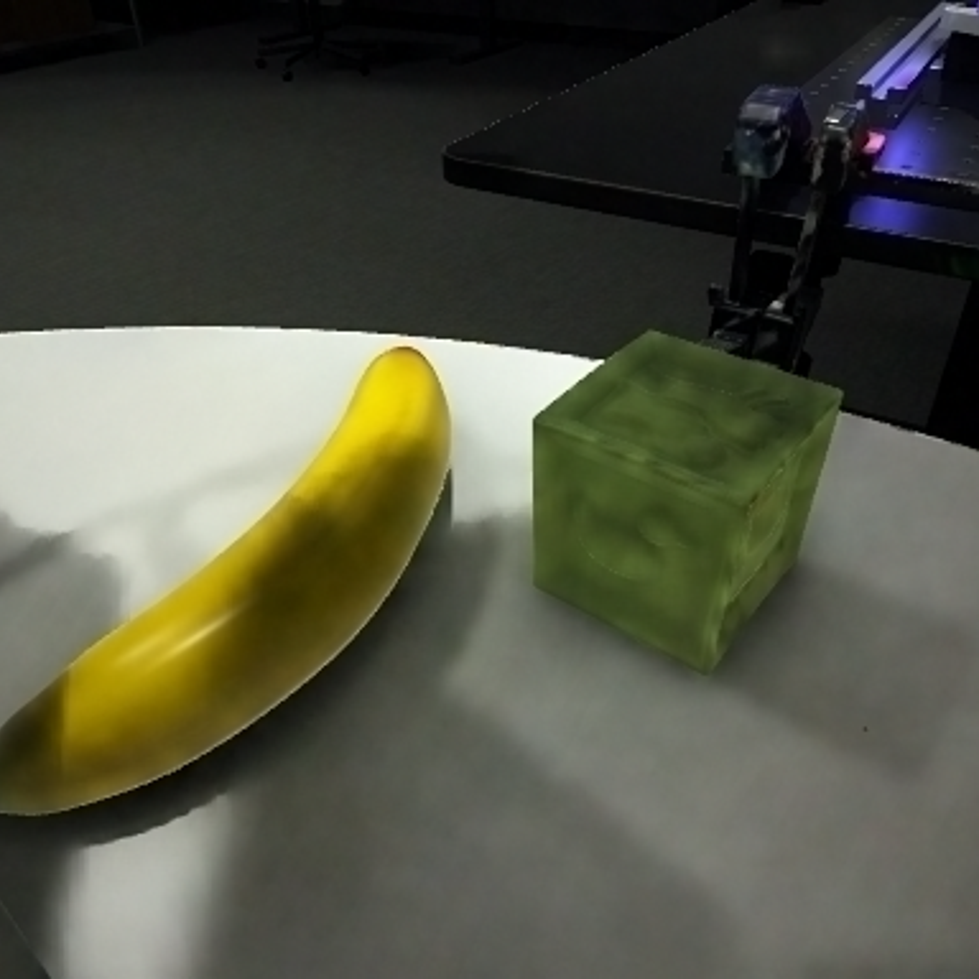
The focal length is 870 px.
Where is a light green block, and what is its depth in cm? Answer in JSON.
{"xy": [681, 567], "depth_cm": 19.9}
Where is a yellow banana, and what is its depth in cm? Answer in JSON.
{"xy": [386, 447], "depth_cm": 22.6}
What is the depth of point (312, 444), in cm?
28.7
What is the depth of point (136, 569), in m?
0.239
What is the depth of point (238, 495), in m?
0.265
